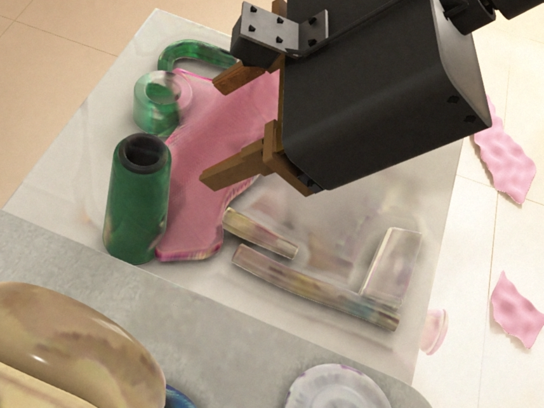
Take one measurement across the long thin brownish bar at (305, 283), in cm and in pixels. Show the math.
True size ≈ 13.0 cm
Opposite edges: (234, 253), (398, 324)
Size in pixels = sqrt((398 - 234)^2 + (324 - 253)^2) = 179 px
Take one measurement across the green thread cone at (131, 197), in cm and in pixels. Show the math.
True size ≈ 4.1 cm
Opposite edges: (107, 194), (168, 202)
Size in pixels = sqrt((168 - 107)^2 + (202 - 194)^2) = 62 px
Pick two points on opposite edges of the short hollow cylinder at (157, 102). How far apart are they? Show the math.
True size ≈ 4.7 cm
Opposite edges: (133, 96), (187, 109)
Size in pixels = sqrt((187 - 133)^2 + (109 - 96)^2) = 56 px
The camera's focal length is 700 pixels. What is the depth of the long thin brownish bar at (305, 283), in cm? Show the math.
Distance = focal length * true size / size in pixels = 700 * 13.0 / 179 = 50.8 cm
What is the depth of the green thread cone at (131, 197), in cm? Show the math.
Distance = focal length * true size / size in pixels = 700 * 4.1 / 62 = 46.3 cm
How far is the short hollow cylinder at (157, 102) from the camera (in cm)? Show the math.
Distance = focal length * true size / size in pixels = 700 * 4.7 / 56 = 58.8 cm
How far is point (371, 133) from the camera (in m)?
0.32
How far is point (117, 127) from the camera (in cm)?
60.1
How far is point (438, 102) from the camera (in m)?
0.30
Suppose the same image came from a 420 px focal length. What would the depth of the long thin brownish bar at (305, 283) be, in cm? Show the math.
Distance = focal length * true size / size in pixels = 420 * 13.0 / 179 = 30.5 cm
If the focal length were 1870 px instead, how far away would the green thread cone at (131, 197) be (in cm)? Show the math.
Distance = focal length * true size / size in pixels = 1870 * 4.1 / 62 = 123.7 cm
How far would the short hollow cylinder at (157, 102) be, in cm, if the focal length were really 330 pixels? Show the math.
Distance = focal length * true size / size in pixels = 330 * 4.7 / 56 = 27.7 cm
